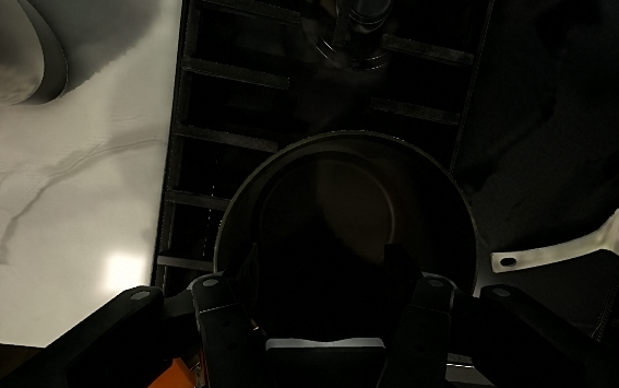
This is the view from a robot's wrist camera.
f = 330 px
d(the spot at [445, 339], the black stovetop grate near [191, 50])	12 inches
the black stovetop grate near [191, 50] camera depth	12 inches
the spot at [405, 279] camera range	5 inches
nearer item, the spot at [468, 115] vs the spot at [445, 339]	the spot at [445, 339]
extra depth of the spot at [360, 44] over the spot at [260, 330]	5 inches
depth to the spot at [157, 141]	13 inches
